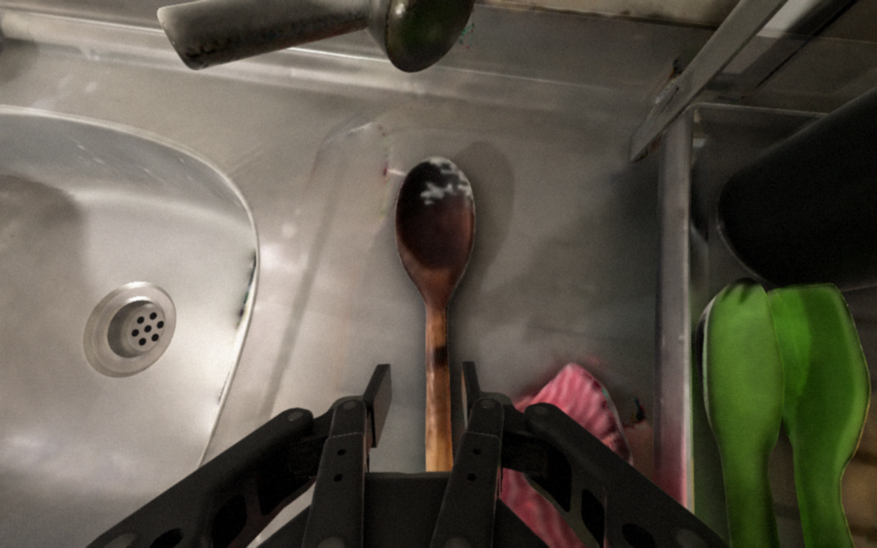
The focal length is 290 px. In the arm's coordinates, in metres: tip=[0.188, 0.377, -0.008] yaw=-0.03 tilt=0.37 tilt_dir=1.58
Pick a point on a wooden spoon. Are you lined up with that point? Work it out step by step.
Wooden spoon: at (432, 217)
Going straight down, the gripper lands at: (428, 376)
Gap right in the picture ≈ 0.003 m
Gap up in the picture ≈ 0.103 m
Picture right, in the arm's axes = (cos(yaw), sin(yaw)) = (cos(-0.03), sin(-0.03)) = (1.000, -0.030)
Picture up, in the arm's axes = (-sin(yaw), cos(yaw)) = (0.030, 1.000)
Move = gap right · picture right + gap up · picture up = 0.003 · (1.000, -0.030) + 0.103 · (0.030, 1.000) = (0.006, 0.103) m
Target = tip + move = (0.188, 0.377) + (0.006, 0.103) = (0.194, 0.480) m
Distance to move = √(0.006² + 0.103²) = 0.103 m
Lined up (within 0.02 m)? 0.103 ≥ 0.02, so no
